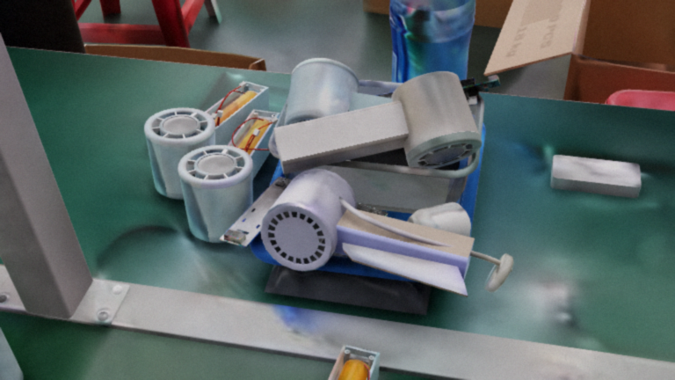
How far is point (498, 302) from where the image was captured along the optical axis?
602mm

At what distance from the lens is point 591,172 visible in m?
0.69

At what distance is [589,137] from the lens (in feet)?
2.43

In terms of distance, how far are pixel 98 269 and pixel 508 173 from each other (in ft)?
1.16

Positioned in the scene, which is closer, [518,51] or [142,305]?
[142,305]

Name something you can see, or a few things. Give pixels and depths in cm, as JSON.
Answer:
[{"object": "rectangular block", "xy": [595, 180], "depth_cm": 67.9}, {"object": "handheld fan", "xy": [410, 121], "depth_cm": 60.7}]

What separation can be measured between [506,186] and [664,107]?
2.226ft

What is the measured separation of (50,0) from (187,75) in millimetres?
248

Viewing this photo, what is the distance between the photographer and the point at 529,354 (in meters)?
0.57

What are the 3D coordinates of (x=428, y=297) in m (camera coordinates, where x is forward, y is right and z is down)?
(0.601, 0.068, 0.080)

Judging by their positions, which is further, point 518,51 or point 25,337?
point 518,51

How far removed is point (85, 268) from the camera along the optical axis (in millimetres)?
613

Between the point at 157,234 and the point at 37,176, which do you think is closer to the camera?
the point at 37,176

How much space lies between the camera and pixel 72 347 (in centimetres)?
59.2

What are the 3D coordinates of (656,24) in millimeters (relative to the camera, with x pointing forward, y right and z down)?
(2001, 789, -409)

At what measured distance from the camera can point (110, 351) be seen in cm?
58.7

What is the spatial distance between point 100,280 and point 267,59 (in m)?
1.64

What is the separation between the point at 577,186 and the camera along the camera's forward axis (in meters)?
0.68
